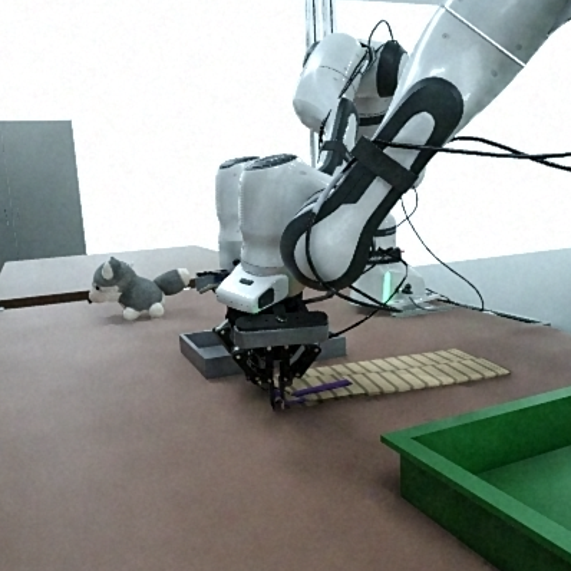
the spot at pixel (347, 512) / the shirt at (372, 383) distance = 0.366 m
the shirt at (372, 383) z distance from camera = 0.953 m
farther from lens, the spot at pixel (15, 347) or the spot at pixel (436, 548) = the spot at pixel (15, 347)
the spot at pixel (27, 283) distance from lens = 2.400 m
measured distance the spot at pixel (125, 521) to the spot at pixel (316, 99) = 0.748 m
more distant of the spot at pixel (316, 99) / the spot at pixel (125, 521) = the spot at pixel (316, 99)
